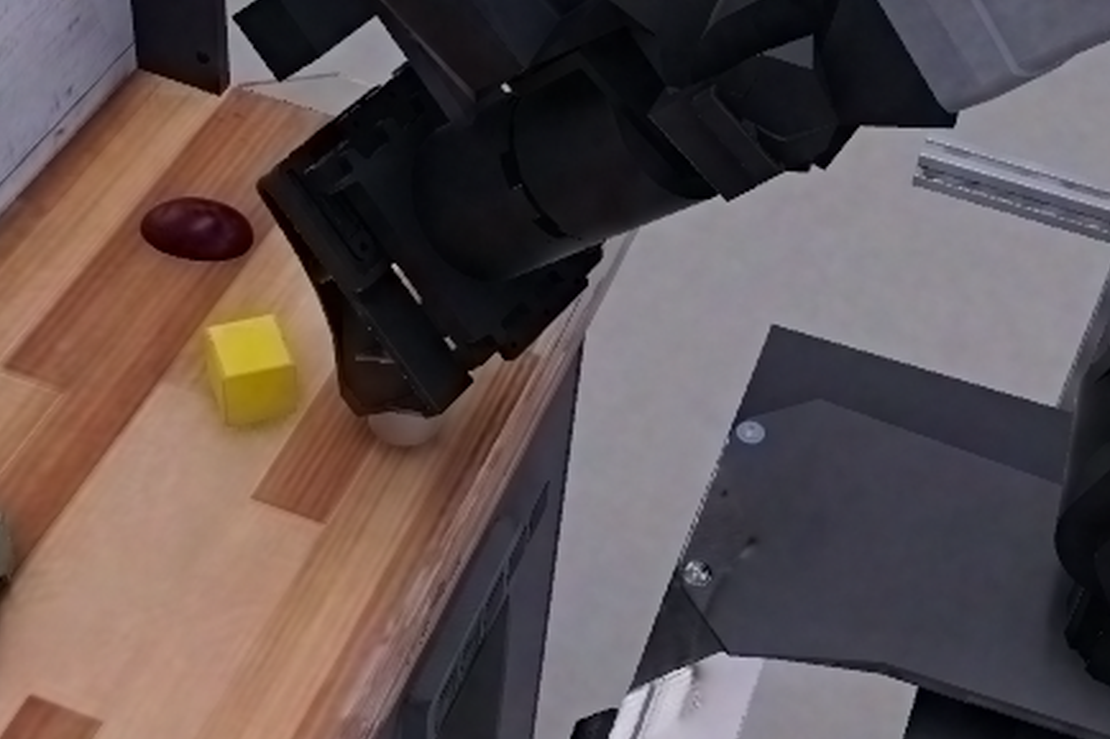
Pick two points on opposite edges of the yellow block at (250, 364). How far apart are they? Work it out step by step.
True span ~ 3.9 cm
Endpoints: (241, 319), (261, 418)
Span in the image = sqrt((261 - 241)**2 + (418 - 319)**2) = 101 px
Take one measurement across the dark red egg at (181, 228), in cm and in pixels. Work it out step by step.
True span ~ 4.8 cm
Endpoints: (138, 228), (252, 228)
Span in the image = 252 - 138 = 114 px
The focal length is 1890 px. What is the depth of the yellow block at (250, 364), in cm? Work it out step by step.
Distance = focal length * true span / span in the image = 1890 * 3.9 / 101 = 73.0 cm
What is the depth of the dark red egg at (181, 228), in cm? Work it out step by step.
Distance = focal length * true span / span in the image = 1890 * 4.8 / 114 = 79.6 cm
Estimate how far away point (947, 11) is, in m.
0.490
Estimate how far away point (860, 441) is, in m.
0.729
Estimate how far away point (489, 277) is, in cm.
63.7
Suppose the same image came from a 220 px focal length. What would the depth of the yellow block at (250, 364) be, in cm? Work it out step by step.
Distance = focal length * true span / span in the image = 220 * 3.9 / 101 = 8.5 cm
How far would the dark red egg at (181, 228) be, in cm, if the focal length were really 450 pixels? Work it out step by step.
Distance = focal length * true span / span in the image = 450 * 4.8 / 114 = 18.9 cm
